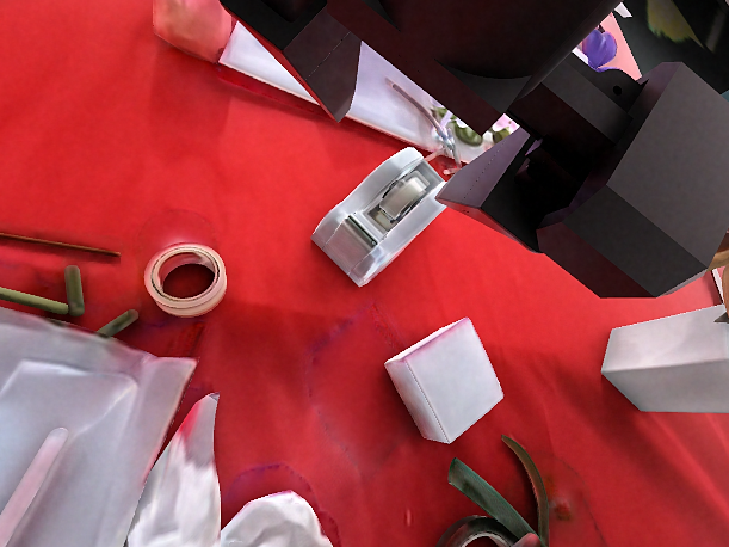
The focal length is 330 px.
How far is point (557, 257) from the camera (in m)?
0.103
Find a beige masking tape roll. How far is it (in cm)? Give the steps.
Location: (202, 302)
Endpoints: (185, 242), (185, 317)
Span in the image = 317 − 242 = 75 px
Actual span ≈ 3.9 cm
Distance = focal length × actual span / span in the image = 330 × 3.9 / 75 = 17.2 cm
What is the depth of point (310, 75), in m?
0.126
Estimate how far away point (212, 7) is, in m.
0.232
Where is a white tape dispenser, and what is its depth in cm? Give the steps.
Location: (347, 227)
Endpoints: (356, 187), (411, 242)
Span in the image = √((411 − 356)² + (242 − 187)²) = 78 px
Actual span ≈ 5.2 cm
Distance = focal length × actual span / span in the image = 330 × 5.2 / 78 = 22.0 cm
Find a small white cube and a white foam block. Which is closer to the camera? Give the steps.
Small white cube: at (451, 397), depth ≈ 18.0 cm
White foam block: at (724, 376), depth ≈ 20.9 cm
Compare the depths: 18.0 < 20.9
Closer: small white cube
